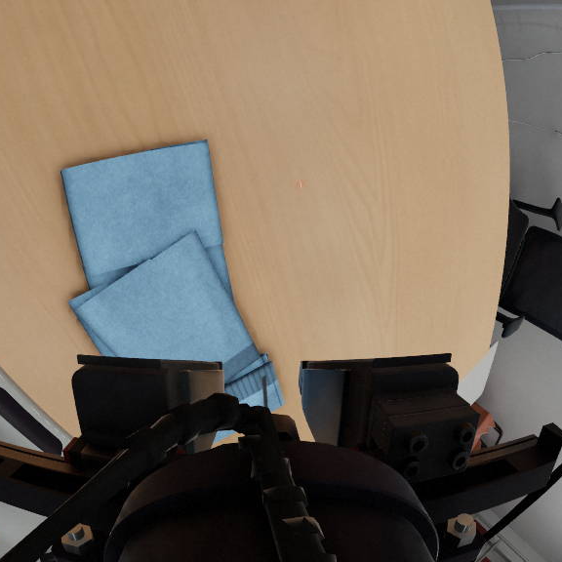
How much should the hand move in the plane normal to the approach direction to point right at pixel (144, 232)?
0.093 m to the left and 0.069 m up
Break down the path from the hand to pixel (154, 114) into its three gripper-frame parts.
0.082 m to the left, 0.162 m up and 0.103 m forward
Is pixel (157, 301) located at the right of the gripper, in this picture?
Nope
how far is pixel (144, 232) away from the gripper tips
0.165 m
